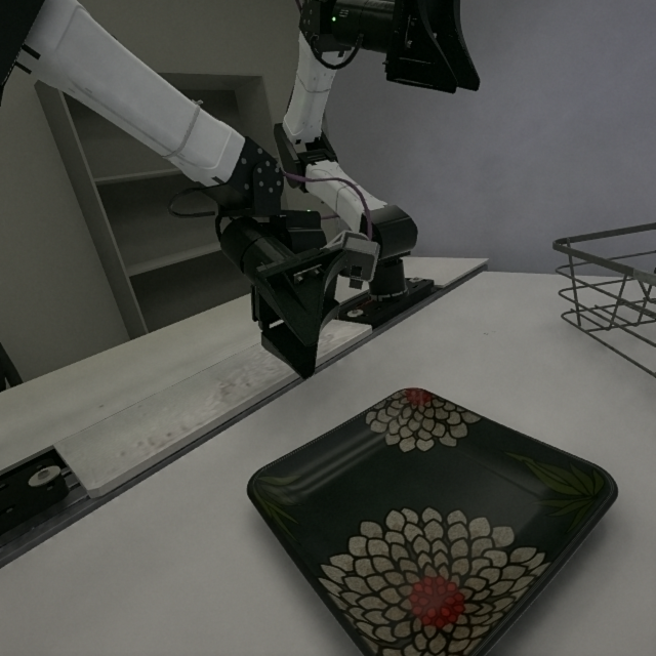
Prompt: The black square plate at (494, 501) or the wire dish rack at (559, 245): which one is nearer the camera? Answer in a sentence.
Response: The black square plate is closer to the camera.

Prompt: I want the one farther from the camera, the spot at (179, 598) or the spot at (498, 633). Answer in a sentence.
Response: My answer is the spot at (179, 598).

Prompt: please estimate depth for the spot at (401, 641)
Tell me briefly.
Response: Approximately 0.204m.

